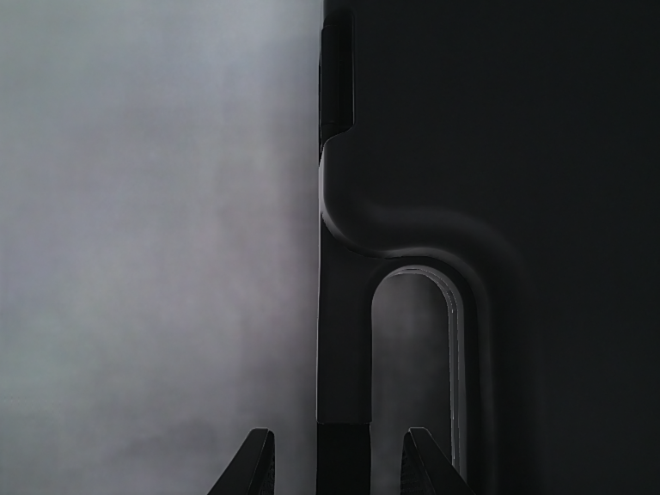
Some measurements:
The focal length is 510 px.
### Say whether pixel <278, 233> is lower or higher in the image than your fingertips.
higher

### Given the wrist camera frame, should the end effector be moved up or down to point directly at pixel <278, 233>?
up

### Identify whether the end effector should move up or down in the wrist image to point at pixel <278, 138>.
up

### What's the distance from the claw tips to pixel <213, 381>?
about 5.2 cm

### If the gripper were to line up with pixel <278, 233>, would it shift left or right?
left

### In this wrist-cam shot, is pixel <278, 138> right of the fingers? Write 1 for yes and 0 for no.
0

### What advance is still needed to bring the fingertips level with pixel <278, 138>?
about 7.1 cm

